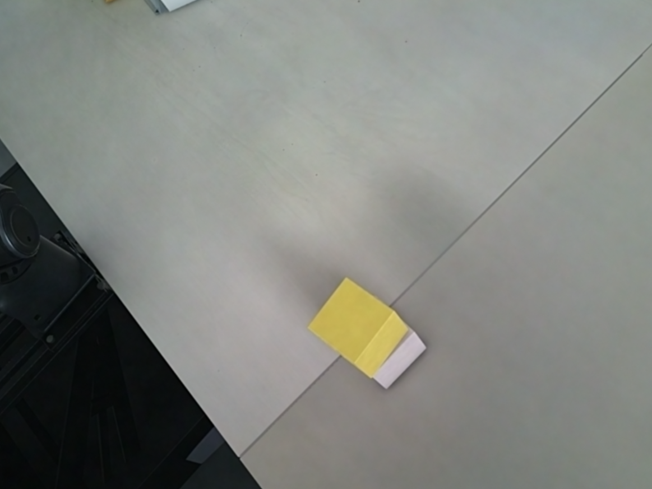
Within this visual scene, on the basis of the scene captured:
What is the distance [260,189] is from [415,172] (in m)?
0.194

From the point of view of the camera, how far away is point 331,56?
966 mm

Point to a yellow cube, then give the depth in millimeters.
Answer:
(355, 311), 691 millimeters

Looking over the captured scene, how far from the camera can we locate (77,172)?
1026mm

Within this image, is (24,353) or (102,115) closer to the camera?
(24,353)

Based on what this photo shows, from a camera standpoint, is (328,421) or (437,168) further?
(437,168)

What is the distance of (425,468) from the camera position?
0.736 m

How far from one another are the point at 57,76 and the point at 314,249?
0.524 meters

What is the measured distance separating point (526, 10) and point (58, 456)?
1.184 m

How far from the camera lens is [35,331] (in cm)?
89.7

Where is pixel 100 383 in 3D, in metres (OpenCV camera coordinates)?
(-0.368, 0.228, 1.226)

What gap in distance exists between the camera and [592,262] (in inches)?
29.96

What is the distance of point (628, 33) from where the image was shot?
0.846m

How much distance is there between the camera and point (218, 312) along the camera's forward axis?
87.4 cm

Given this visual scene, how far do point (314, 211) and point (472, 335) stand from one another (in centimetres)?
24.0

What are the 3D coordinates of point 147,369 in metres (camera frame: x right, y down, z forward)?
(-0.360, 0.252, 1.517)

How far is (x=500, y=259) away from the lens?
793 millimetres

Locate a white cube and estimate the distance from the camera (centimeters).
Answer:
[414, 347], 75.4 centimeters

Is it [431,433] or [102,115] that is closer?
[431,433]
